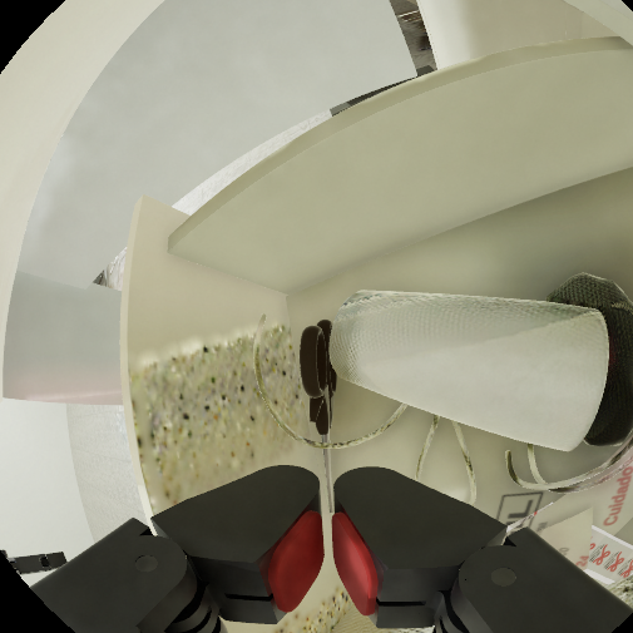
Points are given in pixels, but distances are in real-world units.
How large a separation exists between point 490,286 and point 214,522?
0.679 ft

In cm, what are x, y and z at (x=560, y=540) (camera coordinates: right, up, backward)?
(16.8, -16.4, -10.5)

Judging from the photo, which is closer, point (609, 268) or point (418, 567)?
point (418, 567)

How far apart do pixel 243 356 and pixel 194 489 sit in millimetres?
104

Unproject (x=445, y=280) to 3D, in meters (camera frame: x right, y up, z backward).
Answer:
(0.095, 0.027, -0.197)

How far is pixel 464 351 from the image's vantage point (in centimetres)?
12.6

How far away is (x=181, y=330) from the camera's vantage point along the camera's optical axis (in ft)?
0.56

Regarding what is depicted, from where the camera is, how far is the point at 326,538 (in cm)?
20.7

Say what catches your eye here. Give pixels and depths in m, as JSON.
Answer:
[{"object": "white tapered cylinder", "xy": [414, 342], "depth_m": 0.143}, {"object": "dark handled scissors", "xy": [312, 352], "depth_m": 0.173}, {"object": "speckled off-white cord", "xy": [623, 351], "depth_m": 0.095}]

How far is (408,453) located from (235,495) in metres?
0.15

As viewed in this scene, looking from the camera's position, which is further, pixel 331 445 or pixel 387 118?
pixel 331 445

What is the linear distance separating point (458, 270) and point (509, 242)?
4.6 centimetres

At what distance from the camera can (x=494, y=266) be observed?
0.583 feet

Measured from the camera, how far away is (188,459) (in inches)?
5.64

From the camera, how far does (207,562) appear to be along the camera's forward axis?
0.162 feet

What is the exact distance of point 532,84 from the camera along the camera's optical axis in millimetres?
75

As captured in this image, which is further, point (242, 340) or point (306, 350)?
point (242, 340)

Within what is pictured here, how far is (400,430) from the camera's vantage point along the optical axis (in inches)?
7.80
